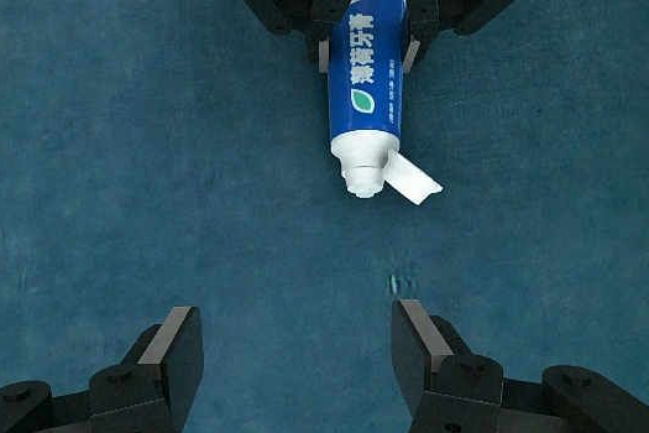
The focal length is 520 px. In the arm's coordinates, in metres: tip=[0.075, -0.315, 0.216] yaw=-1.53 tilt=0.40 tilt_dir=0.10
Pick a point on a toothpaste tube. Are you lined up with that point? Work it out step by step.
Toothpaste tube: pixel (361, 114)
Going straight down, the gripper lands at: (306, 327)
Offset right in the picture ≈ 0.032 m
Offset up in the picture ≈ 0.107 m
Picture right, in the arm's axes = (cos(yaw), sin(yaw)) = (cos(-1.53), sin(-1.53)) = (0.041, -0.999)
Picture up, in the arm's axes = (-sin(yaw), cos(yaw)) = (0.999, 0.041)
Move = offset right × picture right + offset up × picture up = 0.032 × (0.041, -0.999) + 0.107 × (0.999, 0.041) = (0.108, -0.028) m
New position = tip + move = (0.075, -0.315) + (0.108, -0.028) = (0.183, -0.343) m
Length of the move = √(0.108² + (-0.028)²) = 0.112 m
Lined up (within 0.02 m)? 0.112 ≥ 0.02, so no
